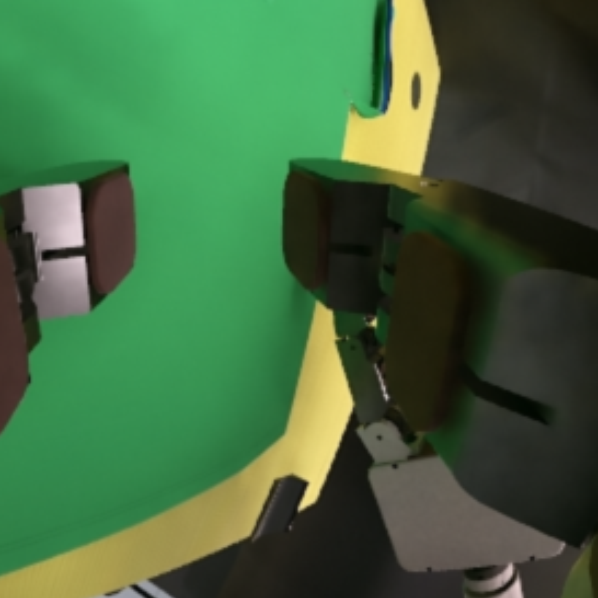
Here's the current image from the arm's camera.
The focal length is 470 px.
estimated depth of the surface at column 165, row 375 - 26.9 centimeters
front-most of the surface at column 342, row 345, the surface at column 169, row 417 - the surface at column 169, row 417
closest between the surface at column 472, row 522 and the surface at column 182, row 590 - the surface at column 472, row 522
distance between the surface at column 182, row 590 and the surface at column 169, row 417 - 136.6 centimeters
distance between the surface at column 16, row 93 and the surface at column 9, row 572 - 24.0 centimeters
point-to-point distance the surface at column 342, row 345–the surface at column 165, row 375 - 15.4 centimeters
